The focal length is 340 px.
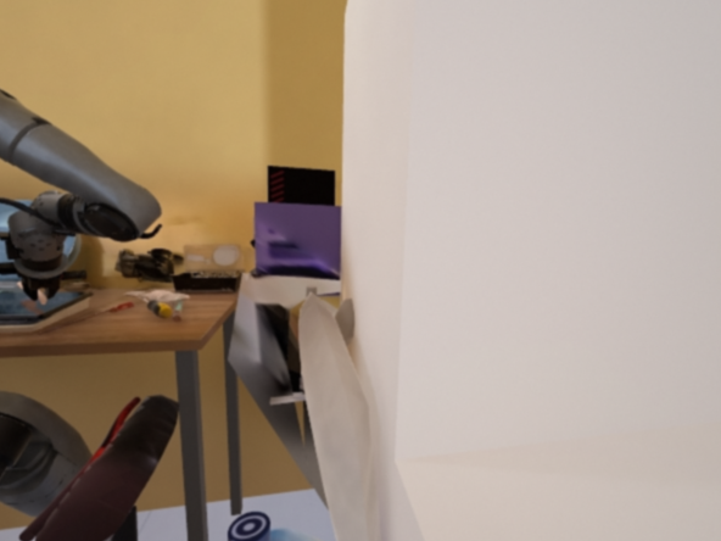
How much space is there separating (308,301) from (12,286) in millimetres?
840

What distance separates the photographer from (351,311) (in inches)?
21.38

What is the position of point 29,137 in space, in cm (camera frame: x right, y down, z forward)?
(-38.3, -15.4, 43.3)

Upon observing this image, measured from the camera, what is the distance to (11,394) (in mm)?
493

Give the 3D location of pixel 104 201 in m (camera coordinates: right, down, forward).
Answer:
(-0.324, -0.086, 0.463)

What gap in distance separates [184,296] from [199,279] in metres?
0.145

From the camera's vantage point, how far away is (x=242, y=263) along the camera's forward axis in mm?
1050

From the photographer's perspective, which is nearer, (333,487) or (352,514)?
(352,514)

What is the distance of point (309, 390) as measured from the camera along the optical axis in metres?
0.388

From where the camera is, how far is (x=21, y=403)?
492 mm

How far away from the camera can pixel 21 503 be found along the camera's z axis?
1.722 feet

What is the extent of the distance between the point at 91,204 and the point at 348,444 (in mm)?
439

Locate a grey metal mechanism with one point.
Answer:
(130, 262)

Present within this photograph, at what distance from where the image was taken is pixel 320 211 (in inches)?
28.55

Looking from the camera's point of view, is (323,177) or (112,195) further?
(323,177)

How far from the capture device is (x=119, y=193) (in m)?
0.466

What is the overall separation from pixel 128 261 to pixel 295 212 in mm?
553

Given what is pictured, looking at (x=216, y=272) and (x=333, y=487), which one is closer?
(x=333, y=487)
